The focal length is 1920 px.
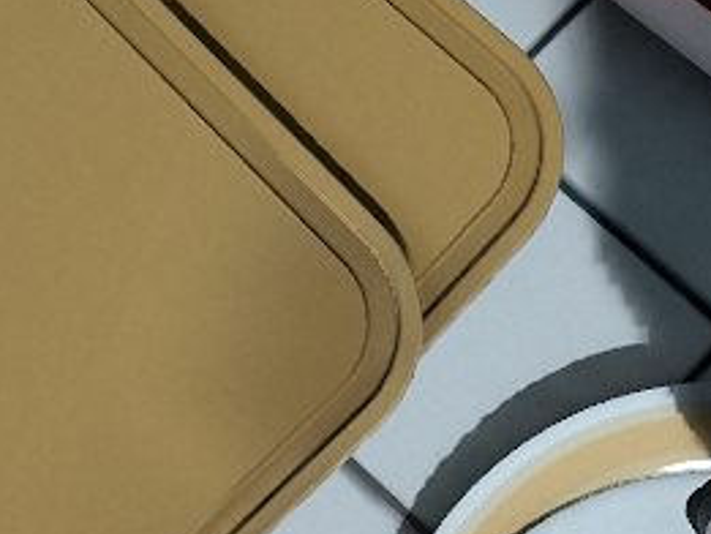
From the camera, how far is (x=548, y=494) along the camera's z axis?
0.56m

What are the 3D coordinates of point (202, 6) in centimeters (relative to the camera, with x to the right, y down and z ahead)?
(-3.7, -6.4, 46.8)

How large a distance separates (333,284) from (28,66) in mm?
91

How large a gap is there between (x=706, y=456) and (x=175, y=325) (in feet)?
0.61

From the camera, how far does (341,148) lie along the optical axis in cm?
46.0

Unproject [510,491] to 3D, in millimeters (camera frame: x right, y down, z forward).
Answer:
(45, 65, 557)

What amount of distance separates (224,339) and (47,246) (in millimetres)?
47

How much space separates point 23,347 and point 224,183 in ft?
0.20

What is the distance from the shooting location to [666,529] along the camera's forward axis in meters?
0.55

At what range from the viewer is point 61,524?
1.441 ft

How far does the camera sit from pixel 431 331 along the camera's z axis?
449mm

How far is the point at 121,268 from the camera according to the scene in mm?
449

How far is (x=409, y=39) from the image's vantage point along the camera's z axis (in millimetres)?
464

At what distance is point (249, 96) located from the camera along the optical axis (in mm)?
454

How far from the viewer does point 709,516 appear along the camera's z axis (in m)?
0.45

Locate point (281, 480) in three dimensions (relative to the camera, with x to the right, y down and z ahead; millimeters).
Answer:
(-17, 49, 440)

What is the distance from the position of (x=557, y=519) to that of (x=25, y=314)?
18.1 cm

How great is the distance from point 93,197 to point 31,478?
0.219 ft
